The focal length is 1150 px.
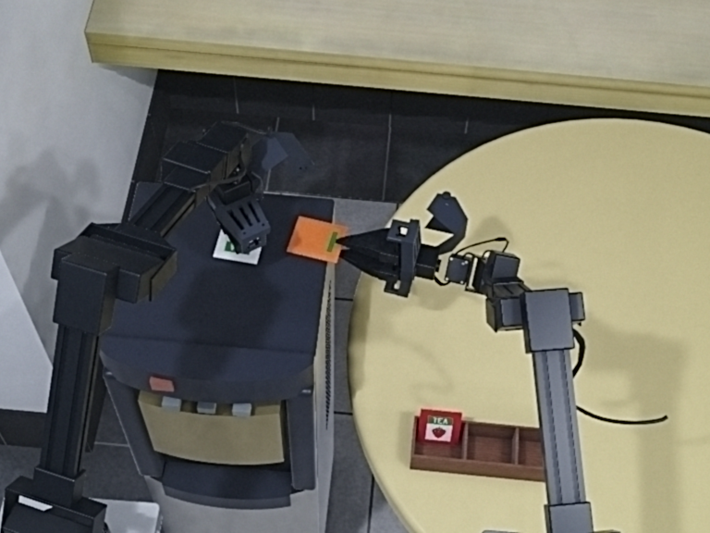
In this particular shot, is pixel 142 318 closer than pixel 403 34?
Yes

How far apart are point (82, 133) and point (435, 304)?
832 millimetres

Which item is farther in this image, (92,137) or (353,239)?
(92,137)

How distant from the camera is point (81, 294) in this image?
1161 millimetres

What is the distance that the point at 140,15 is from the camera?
7.417 ft

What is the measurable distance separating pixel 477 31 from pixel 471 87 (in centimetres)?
10.9

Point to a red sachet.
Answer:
[445,422]

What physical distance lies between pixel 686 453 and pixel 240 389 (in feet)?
2.372

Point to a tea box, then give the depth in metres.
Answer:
(474, 445), 1.790 metres

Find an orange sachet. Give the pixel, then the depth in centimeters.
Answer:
(312, 241), 168.3 centimeters

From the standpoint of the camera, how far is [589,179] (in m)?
2.074

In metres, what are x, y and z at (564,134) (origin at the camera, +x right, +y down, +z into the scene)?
(0.390, -0.245, 2.127)

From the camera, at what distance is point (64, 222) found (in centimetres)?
221.7

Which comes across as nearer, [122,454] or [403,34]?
[403,34]

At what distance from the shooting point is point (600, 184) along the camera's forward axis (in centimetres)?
206.8

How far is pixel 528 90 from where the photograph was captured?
7.396ft

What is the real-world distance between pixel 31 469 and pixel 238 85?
3.583 ft

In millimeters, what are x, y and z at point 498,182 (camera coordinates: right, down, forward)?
(260, -151, 2066)

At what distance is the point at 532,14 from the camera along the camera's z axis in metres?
2.285

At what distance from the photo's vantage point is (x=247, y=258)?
1.665 m
